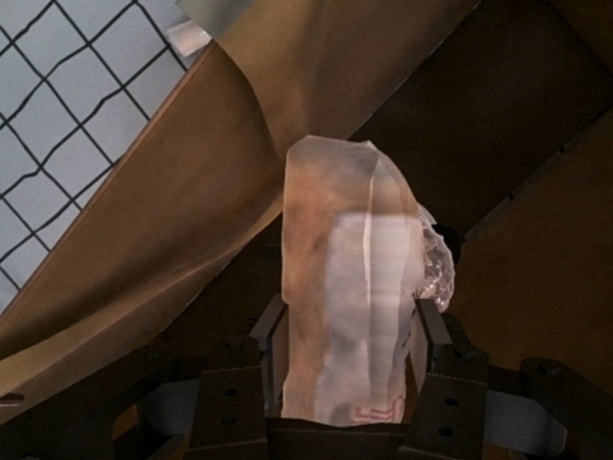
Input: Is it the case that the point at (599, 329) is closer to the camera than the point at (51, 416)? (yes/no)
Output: no
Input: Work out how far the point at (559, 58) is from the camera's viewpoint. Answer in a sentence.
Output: Seen from the camera, the point at (559, 58) lies at a depth of 31.4cm.
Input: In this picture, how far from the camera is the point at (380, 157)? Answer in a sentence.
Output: Looking through the camera, the point at (380, 157) is about 13.8cm away.
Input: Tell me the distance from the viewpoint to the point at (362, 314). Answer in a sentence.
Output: The camera sees the point at (362, 314) at a depth of 12.9cm.
